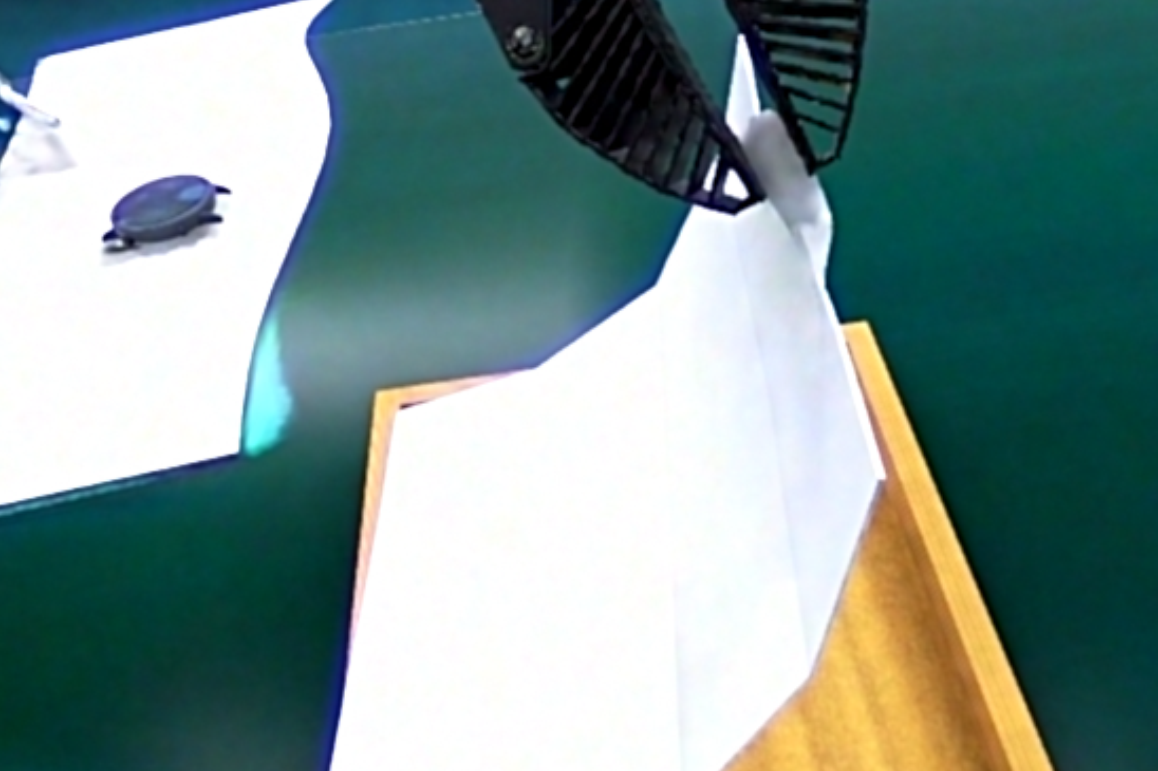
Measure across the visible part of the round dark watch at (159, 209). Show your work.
True size: about 5.4 cm
Edge pixels: (110, 222), (232, 192)
Size in the image = sqrt((232 - 110)^2 + (222 - 192)^2) = 126 px
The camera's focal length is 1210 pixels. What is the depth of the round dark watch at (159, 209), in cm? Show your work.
Distance = focal length * true size / size in the image = 1210 * 5.4 / 126 = 51.9 cm
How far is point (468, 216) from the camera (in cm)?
51.8
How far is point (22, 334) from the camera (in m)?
0.488
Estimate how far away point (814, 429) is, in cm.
20.7
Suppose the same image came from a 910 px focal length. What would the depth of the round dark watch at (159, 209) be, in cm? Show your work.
Distance = focal length * true size / size in the image = 910 * 5.4 / 126 = 39.0 cm
